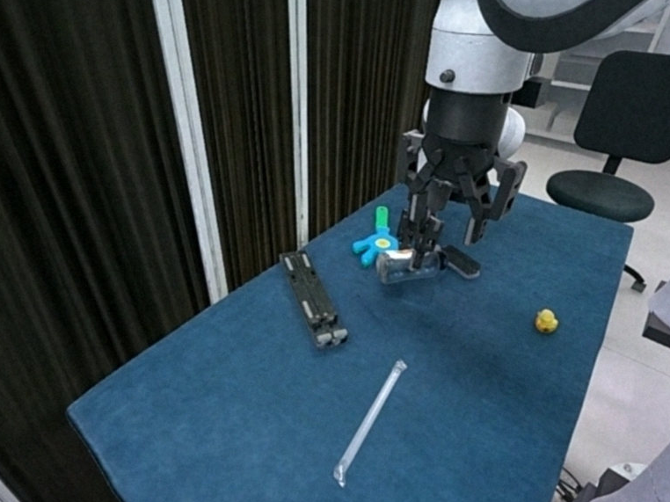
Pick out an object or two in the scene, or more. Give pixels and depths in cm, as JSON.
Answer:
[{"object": "bottle", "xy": [394, 269], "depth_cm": 75.6}, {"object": "chair", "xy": [665, 104], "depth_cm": 182.1}, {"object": "long dark bar", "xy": [309, 288], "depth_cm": 80.3}, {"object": "wrapped plastic straw", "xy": [361, 433], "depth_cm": 57.3}]

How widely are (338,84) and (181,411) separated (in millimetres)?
1134

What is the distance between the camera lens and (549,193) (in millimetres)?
1900

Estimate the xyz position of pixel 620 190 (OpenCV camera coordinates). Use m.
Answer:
(1.289, -0.277, 1.866)

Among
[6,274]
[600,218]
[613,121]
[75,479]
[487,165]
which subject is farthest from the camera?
[613,121]

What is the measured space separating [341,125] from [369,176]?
286 millimetres

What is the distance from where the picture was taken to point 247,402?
619 millimetres

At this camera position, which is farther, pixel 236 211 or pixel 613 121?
pixel 613 121

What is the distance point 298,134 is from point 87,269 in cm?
83.8

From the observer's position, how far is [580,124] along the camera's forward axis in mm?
2047

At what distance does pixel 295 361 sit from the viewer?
683 millimetres

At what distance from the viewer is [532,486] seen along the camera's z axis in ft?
1.774

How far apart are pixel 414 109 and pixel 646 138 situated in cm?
117.4

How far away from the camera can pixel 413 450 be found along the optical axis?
57.1 centimetres

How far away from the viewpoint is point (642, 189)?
74.04 inches

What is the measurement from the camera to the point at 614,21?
8.39 inches

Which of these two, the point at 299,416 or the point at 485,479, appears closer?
the point at 485,479

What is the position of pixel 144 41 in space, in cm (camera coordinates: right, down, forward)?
(-31.9, -34.9, 64.8)
